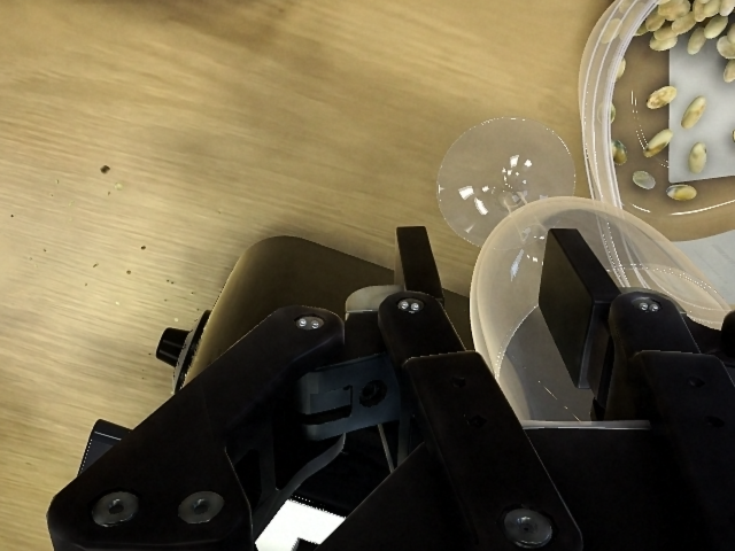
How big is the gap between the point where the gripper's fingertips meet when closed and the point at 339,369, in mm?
65

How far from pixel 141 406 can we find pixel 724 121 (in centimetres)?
39.8

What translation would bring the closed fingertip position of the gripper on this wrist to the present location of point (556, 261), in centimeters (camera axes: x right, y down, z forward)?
(1.5, 0.0, -1.2)

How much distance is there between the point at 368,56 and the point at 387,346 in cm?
29.3

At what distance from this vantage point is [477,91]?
391mm

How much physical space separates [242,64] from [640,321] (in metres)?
0.311

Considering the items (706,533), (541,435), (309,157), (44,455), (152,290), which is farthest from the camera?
(44,455)

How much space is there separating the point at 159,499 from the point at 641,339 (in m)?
0.080

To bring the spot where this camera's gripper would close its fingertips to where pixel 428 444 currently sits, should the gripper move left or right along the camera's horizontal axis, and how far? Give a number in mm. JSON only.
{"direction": "left", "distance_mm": 20}

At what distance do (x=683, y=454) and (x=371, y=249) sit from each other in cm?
34.6

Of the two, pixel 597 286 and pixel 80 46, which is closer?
pixel 597 286

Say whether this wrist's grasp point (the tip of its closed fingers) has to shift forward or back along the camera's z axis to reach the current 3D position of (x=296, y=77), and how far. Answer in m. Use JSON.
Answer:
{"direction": "forward", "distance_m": 0.214}

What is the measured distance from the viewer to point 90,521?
8.1 cm

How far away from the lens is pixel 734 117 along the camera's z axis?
393mm

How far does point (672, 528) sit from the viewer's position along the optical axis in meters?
0.084

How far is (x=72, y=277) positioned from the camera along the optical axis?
1.434 ft

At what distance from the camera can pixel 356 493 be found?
10.64 inches

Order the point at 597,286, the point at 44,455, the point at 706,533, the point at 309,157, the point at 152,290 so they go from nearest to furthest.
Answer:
the point at 706,533 → the point at 597,286 → the point at 309,157 → the point at 152,290 → the point at 44,455

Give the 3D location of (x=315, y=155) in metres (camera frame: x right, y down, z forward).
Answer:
(-0.030, -0.068, 0.406)

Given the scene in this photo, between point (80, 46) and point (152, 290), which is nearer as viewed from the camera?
point (80, 46)

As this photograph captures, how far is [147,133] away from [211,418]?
0.335 m

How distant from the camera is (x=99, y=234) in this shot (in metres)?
0.426

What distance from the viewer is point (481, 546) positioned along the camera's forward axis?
0.074m

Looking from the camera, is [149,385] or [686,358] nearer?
[686,358]

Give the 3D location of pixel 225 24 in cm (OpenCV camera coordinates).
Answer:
(-7.5, -13.3, 37.7)

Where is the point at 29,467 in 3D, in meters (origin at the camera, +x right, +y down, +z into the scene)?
(-0.237, 0.135, 0.497)

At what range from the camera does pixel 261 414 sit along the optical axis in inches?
4.13
